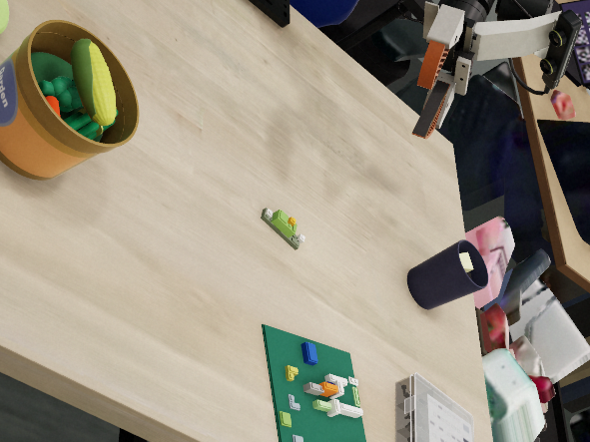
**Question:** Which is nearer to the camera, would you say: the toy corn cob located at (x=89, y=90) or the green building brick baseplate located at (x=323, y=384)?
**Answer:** the toy corn cob

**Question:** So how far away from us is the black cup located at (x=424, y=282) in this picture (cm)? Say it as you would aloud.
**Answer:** one hundred sixty-three centimetres

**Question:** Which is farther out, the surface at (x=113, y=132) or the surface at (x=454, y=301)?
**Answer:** the surface at (x=454, y=301)

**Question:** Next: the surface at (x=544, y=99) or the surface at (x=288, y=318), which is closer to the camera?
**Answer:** the surface at (x=288, y=318)

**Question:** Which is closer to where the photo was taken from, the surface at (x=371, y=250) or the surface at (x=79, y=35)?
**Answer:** the surface at (x=79, y=35)

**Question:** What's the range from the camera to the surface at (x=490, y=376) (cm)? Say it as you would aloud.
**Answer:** one hundred eighty-seven centimetres

